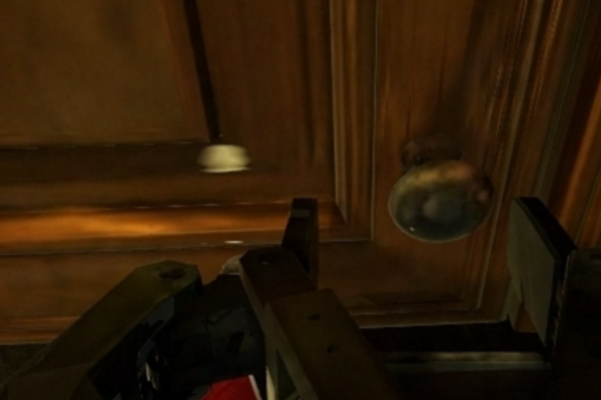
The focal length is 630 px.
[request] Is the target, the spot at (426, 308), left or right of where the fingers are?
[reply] Right.
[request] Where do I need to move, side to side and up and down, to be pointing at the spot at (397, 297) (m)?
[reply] 0.000 meters left and 0.051 meters down should do it.
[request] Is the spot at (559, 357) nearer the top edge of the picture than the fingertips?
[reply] No.
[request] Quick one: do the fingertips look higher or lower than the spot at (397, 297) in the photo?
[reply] The fingertips are higher in the photo.
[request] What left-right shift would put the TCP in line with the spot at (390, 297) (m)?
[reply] From here, 0.003 meters left.
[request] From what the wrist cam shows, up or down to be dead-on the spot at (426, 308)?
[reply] I'd say down.
